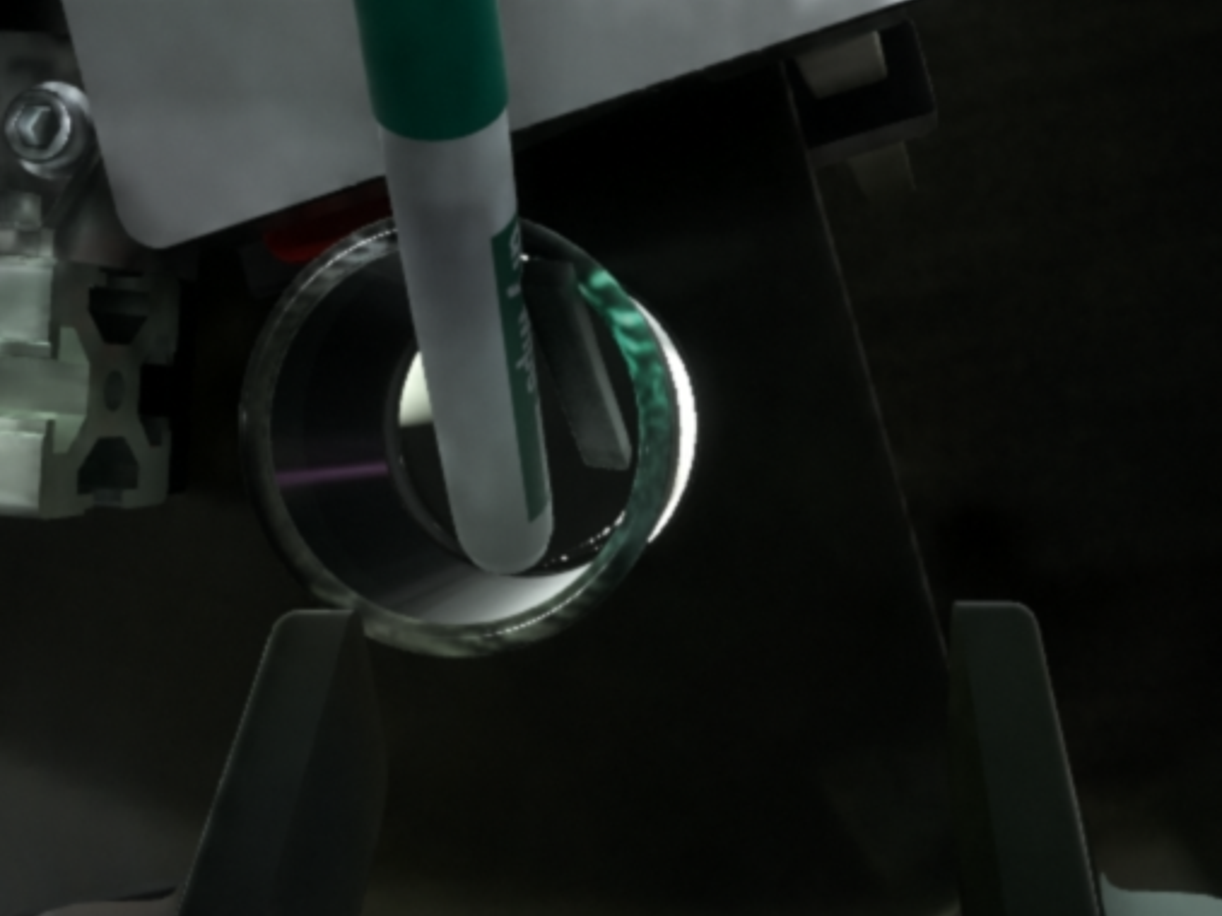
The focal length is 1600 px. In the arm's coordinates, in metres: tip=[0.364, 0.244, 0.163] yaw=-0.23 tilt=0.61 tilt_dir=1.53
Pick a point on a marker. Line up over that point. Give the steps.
Marker: pixel (476, 432)
Where the gripper would land: (807, 535)
Error right in the image ≈ -0.044 m
Error up in the image ≈ 0.018 m
Image right, in the arm's axes = (cos(yaw), sin(yaw)) = (cos(-0.23), sin(-0.23)) = (0.974, -0.228)
Image up, in the arm's axes = (-sin(yaw), cos(yaw)) = (0.228, 0.974)
Move = error right * image right + error up * image up = -0.044 * (0.974, -0.228) + 0.018 * (0.228, 0.974) = (-0.039, 0.028) m
Goal = tip + move = (0.364, 0.244) + (-0.039, 0.028) = (0.325, 0.272) m
Distance to move = sqrt((-0.039)^2 + 0.028^2) = 0.048 m
Lined up already (within 0.02 m)? 0.048 >= 0.02, so no
